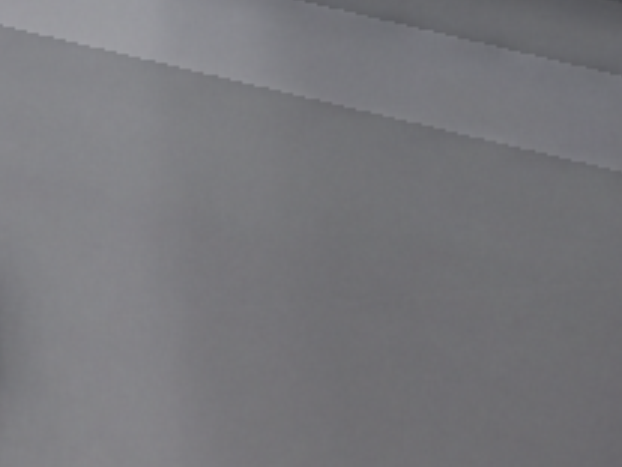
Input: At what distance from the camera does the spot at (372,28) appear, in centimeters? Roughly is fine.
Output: Roughly 74 cm.
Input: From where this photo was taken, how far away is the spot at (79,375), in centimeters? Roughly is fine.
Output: Roughly 75 cm.
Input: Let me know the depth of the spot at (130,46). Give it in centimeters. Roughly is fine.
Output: Roughly 74 cm.
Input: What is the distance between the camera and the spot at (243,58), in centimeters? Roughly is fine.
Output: Roughly 74 cm.
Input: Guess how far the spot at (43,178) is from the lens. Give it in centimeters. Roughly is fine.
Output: Roughly 74 cm.
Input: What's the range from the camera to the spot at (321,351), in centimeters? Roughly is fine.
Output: Roughly 75 cm.
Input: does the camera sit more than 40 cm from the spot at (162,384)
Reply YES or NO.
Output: YES.
